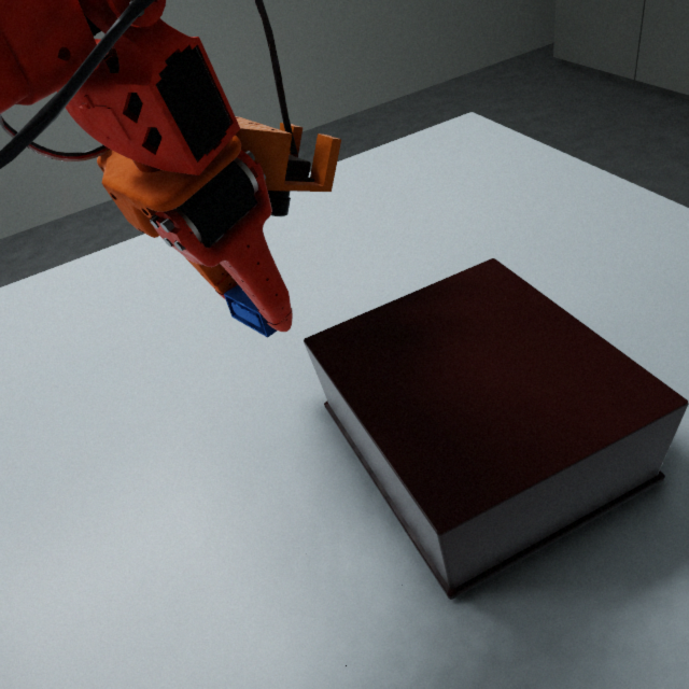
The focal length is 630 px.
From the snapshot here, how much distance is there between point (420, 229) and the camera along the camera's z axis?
1.579ft

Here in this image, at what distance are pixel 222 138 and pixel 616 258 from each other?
28.4 cm

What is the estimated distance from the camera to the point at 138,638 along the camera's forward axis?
26.9cm

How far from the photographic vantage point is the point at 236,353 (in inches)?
15.95

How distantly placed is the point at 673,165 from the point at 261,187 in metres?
2.022

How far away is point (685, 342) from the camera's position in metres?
0.346

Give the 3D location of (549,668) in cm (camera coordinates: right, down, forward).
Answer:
(7.6, 12.0, 23.4)

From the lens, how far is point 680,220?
0.434 m

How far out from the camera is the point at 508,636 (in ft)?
0.802

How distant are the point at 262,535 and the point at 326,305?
6.99 inches

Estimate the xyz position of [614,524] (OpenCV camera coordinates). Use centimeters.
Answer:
(11.7, 7.8, 27.2)

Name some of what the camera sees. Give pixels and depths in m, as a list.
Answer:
- dark red block (486, 374): 0.281 m

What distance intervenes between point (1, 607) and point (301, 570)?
0.468ft

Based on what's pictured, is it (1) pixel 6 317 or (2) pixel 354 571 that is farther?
(1) pixel 6 317

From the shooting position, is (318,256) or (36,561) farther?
(318,256)

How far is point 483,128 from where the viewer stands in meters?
0.600

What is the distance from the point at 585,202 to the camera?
1.545 ft

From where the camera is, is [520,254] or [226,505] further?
[520,254]
